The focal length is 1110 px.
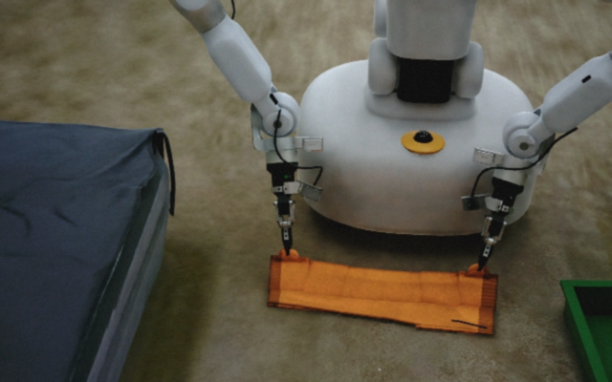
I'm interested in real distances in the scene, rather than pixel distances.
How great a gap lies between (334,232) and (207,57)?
1.033m

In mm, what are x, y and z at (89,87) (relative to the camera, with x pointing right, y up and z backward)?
(-625, 299, -3204)

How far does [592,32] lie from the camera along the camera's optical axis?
3642 mm

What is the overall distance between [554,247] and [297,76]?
1068 millimetres

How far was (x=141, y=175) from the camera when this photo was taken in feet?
7.118

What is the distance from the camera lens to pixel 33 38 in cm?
349.3

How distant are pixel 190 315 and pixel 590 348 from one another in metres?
0.802

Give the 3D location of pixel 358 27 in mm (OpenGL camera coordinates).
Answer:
(171, 537, -3636)

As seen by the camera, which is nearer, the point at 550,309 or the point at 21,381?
the point at 21,381

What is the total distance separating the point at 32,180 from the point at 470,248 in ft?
3.277

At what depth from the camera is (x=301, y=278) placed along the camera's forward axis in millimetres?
2362

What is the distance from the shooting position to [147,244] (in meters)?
2.170

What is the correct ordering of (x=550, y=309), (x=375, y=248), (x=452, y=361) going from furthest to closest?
(x=375, y=248) > (x=550, y=309) > (x=452, y=361)

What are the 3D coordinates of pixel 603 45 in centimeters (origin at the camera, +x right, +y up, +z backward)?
(95.4, 46.7, -355.6)

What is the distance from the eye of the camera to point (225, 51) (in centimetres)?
225.3

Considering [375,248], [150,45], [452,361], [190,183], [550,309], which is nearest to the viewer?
[452,361]

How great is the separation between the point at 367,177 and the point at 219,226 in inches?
15.76

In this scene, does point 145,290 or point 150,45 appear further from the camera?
point 150,45

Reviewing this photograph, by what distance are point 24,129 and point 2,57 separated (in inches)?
44.52

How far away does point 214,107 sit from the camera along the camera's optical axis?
3.114m

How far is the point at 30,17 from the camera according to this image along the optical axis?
11.938 ft

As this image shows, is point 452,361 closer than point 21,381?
No

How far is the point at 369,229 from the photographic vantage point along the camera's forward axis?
2.470 metres
